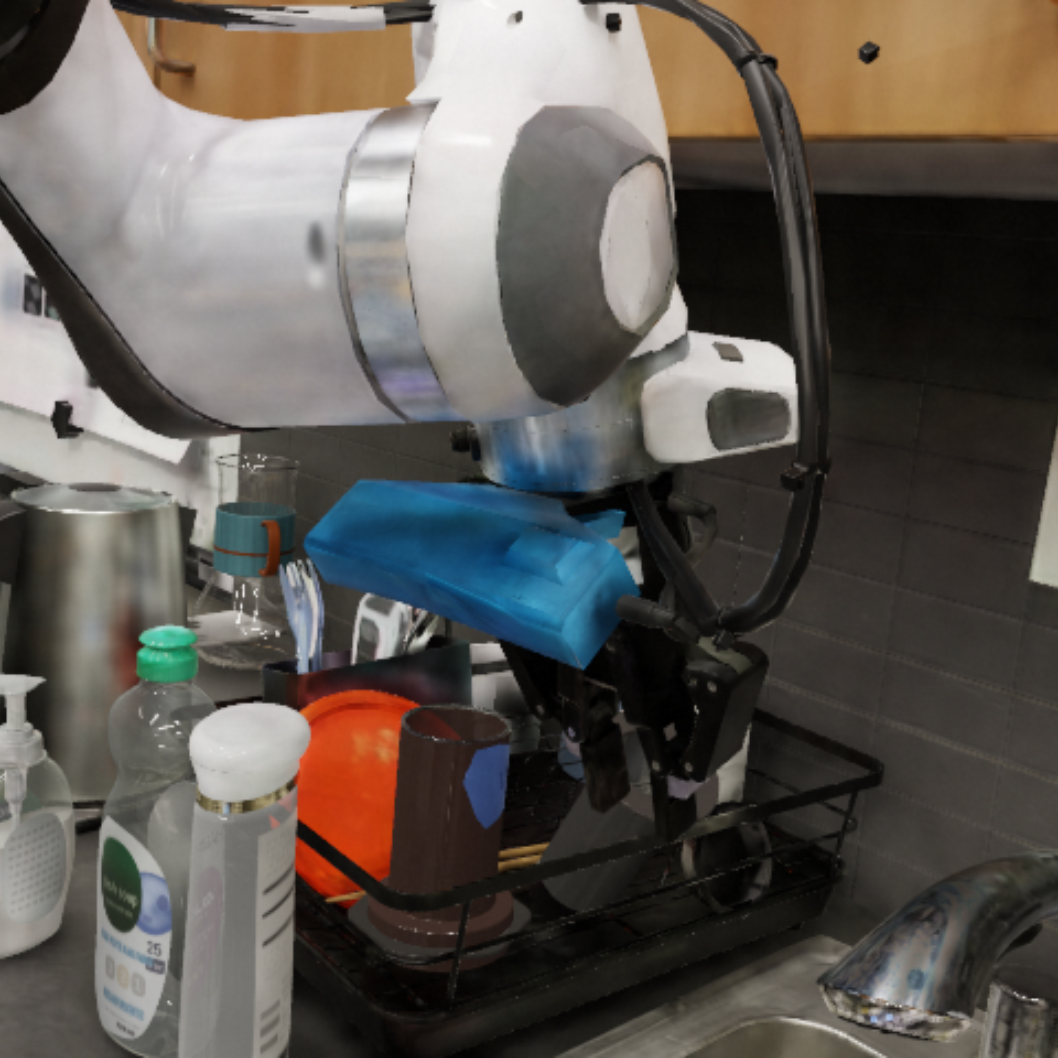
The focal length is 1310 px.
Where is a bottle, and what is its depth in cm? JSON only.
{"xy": [230, 882], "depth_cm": 58.7}
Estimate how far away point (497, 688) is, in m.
1.077
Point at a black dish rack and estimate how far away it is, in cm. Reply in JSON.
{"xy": [397, 898], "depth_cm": 64.7}
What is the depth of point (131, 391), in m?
0.401
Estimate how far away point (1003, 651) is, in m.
0.869
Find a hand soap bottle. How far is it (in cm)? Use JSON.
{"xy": [9, 832], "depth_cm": 77.1}
